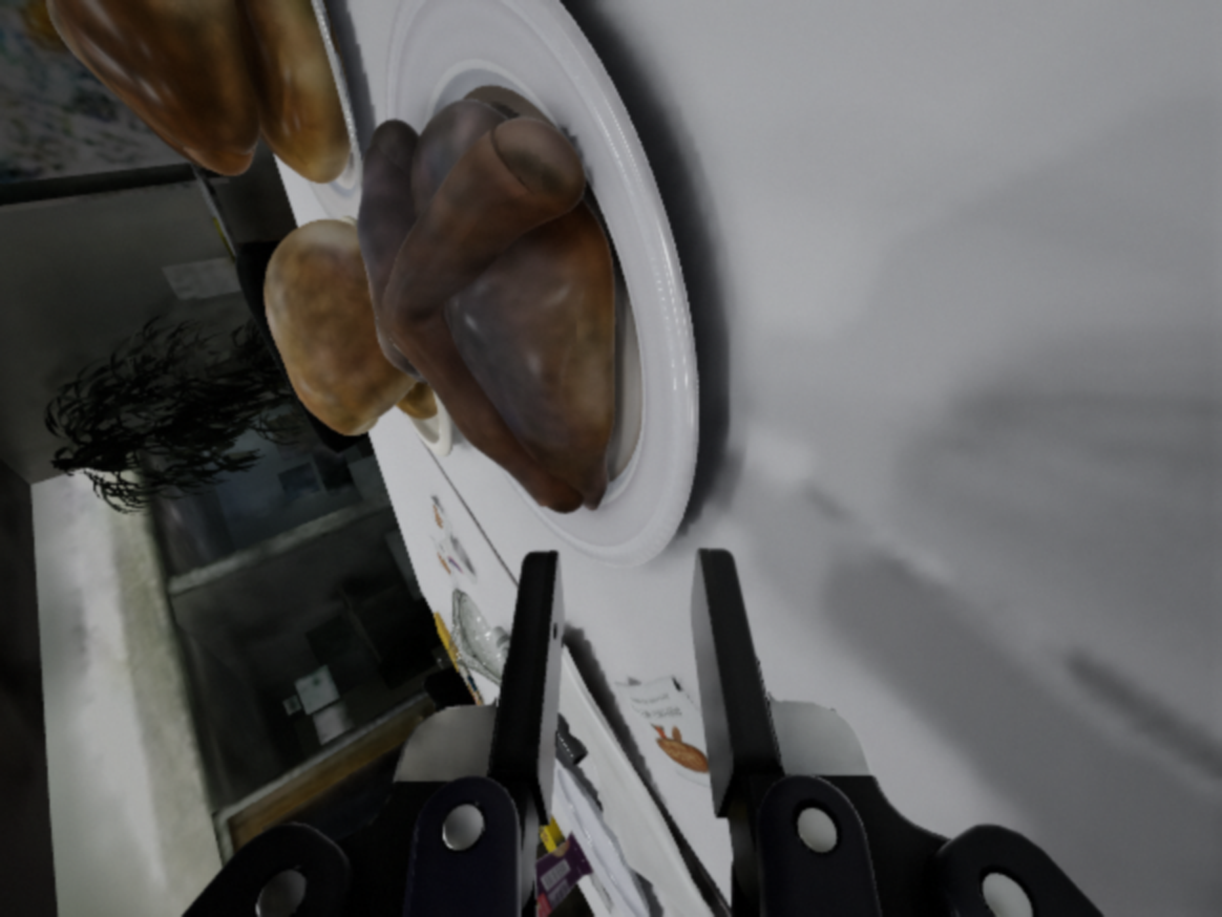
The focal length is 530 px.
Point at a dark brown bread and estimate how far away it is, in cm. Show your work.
Pixel: (501, 304)
Opposite edges: (454, 101), (537, 504)
Size in pixels = sqrt((537 - 454)^2 + (504 - 101)^2) = 411 px
Real size: about 11.9 cm
Distance = focal length * real size / size in pixels = 530 * 11.9 / 411 = 15.3 cm
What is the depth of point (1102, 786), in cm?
8.8
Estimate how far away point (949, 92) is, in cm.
6.9
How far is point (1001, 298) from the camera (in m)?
0.073
